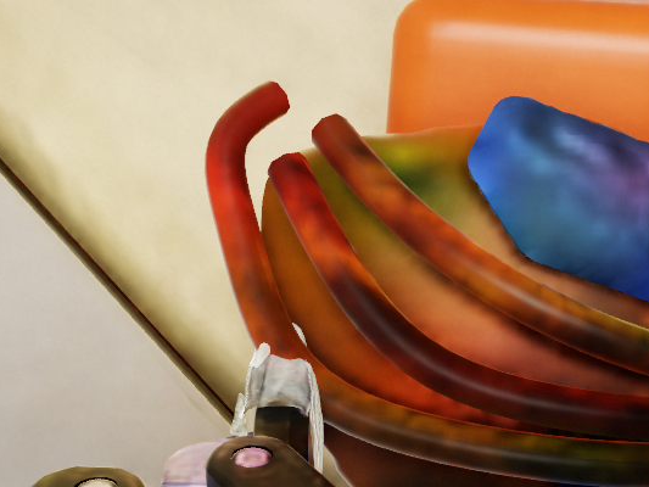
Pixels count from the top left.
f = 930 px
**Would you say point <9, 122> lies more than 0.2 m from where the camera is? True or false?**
True.

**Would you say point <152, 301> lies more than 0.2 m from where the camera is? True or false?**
True.

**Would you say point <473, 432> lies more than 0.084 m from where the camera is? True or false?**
True.

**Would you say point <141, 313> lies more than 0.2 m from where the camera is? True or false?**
True.

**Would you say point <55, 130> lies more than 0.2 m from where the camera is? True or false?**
True.

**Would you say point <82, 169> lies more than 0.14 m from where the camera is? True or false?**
True.

